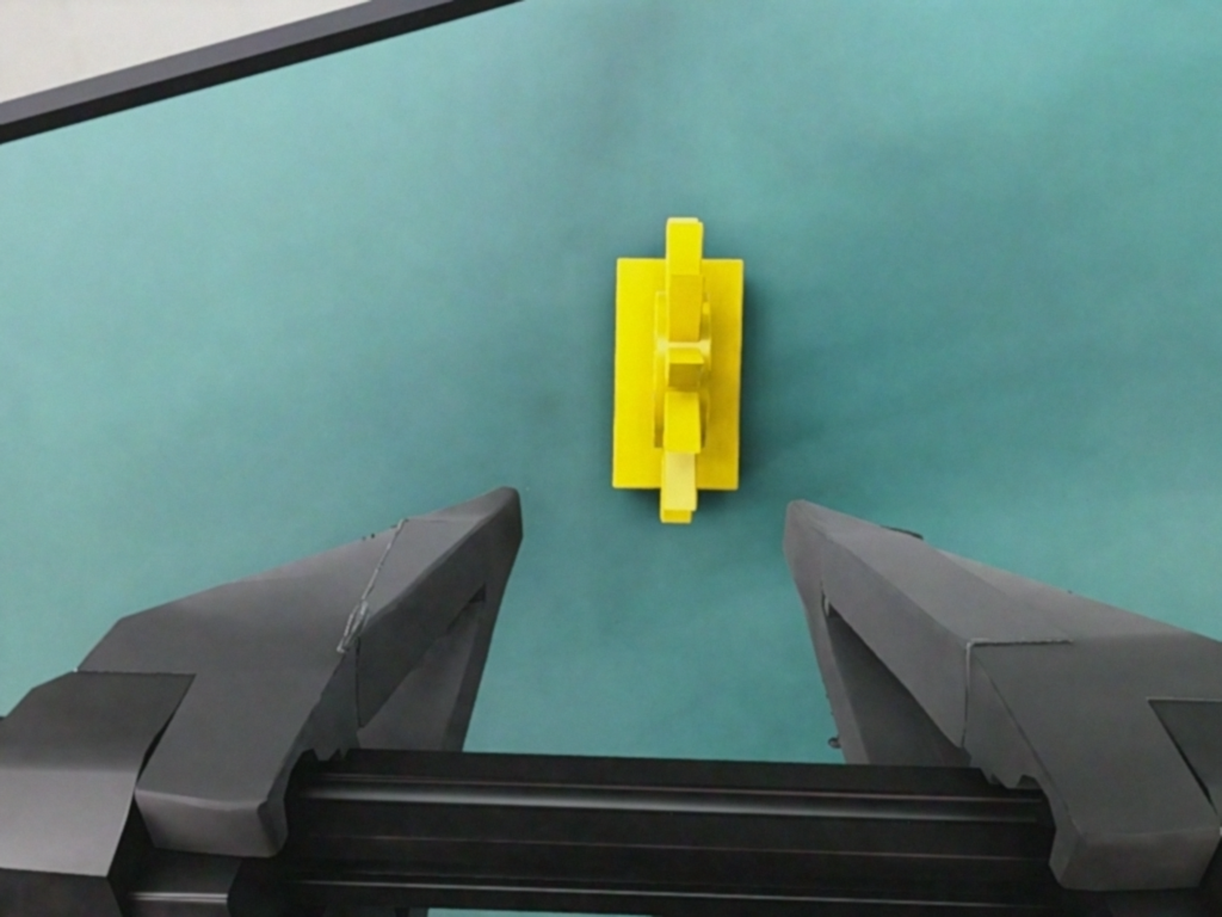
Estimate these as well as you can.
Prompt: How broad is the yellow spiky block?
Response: Approx. 1.0 in

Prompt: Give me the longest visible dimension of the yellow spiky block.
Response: Approx. 2.3 in

